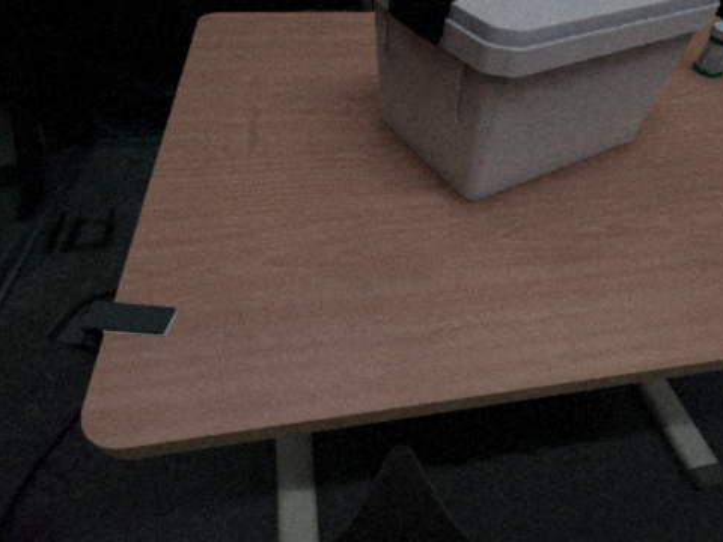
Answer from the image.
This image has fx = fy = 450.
When the spot at <707, 334> and the small jar at <711, 51> are compared by camera distance, the farther is the small jar at <711, 51>.
As far as I can tell, the spot at <705, 334> is 28.4 centimeters from the camera.
The range from the camera to the spot at <289, 225> is 35.9 centimeters.
The camera sees the spot at <229, 151> at a depth of 42.5 centimeters.
Along the camera's viewing axis, the spot at <170, 24> is 154.1 centimeters out.
